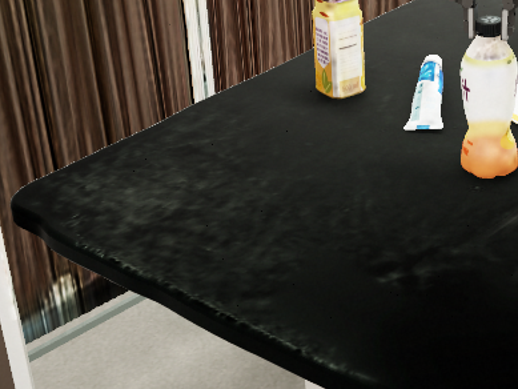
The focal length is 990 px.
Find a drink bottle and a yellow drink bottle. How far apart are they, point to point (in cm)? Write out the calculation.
Drink bottle: pixel (485, 141), depth ≈ 118.0 cm
Yellow drink bottle: pixel (330, 76), depth ≈ 140.5 cm
Gap across the image ≈ 21.2 cm
Depth gap = 140.5 - 118.0 = 22.5 cm
Total distance = sqrt(gap across the image^2 + depth gap^2) = sqrt(21.2^2 + 22.5^2) = 30.9 cm
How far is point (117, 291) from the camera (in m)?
1.868
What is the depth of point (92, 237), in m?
1.102
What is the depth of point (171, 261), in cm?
105.5
